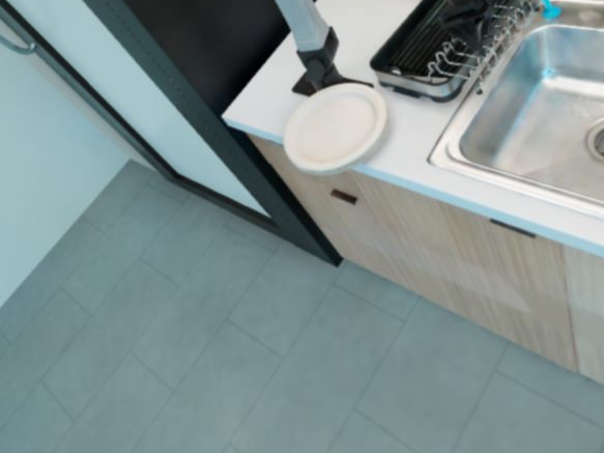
Operator: Tell me: pixel [132, 411] or the beige plate at [350, 107], which is nearer the camera?
Robot: The beige plate at [350, 107].
Operator: What is the depth value of pixel [255, 428]?
Robot: Roughly 1.81 m.
Operator: What's the 3D distance the wire plate stand at [487, 48] to the beige plate at [350, 107]?
Robot: Roughly 0.31 m.
Operator: Who's closer to the camera, pixel [440, 40] or the wire plate stand at [487, 48]?
Robot: The wire plate stand at [487, 48].
Operator: Let me know the depth of pixel [139, 279].
Robot: Roughly 2.38 m.
Operator: Between pixel [440, 40] and pixel [225, 41], what's the distance?
Robot: Roughly 0.52 m.
